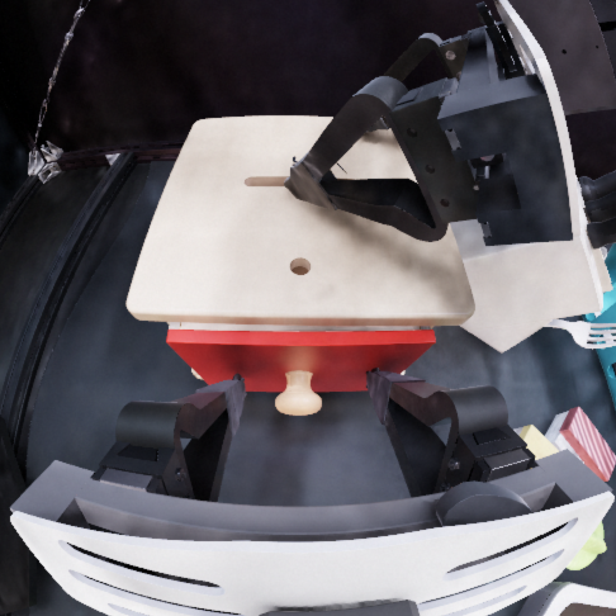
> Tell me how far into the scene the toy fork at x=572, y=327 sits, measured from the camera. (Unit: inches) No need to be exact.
6 inches.
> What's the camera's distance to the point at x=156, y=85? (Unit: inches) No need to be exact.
10 inches.
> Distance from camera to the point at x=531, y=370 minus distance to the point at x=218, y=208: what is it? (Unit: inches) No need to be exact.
3 inches.
